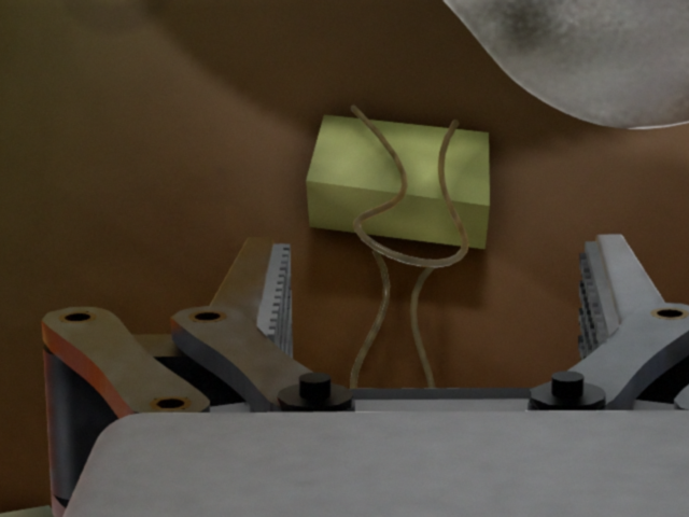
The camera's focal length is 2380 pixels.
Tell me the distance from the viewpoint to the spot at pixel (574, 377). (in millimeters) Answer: 327 mm.
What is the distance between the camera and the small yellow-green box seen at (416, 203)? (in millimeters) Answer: 493 mm.
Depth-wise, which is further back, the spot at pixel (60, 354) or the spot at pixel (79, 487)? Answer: The spot at pixel (60, 354).
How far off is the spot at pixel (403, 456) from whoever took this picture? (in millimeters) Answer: 298 mm.
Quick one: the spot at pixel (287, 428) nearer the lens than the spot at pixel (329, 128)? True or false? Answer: True.
